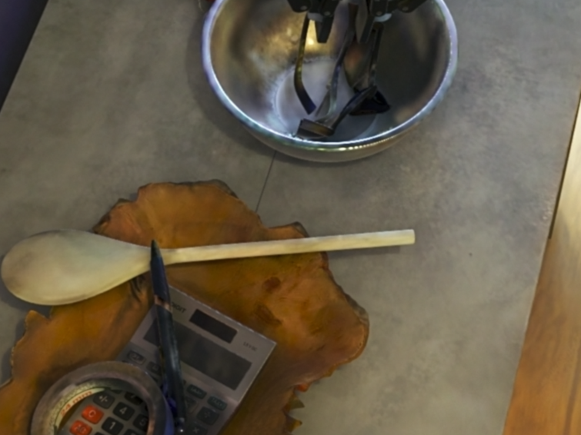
The depth of the pen seen at (173, 390) is 4.4 ft.
The distance from the camera to the tape roll seen at (115, 373) is 4.4 ft.
Looking through the camera, the wooden spoon seen at (45, 259) is about 4.6 ft away.
The pen seen at (173, 390) and the wooden spoon seen at (45, 259) sit about 0.5 ft from each other.
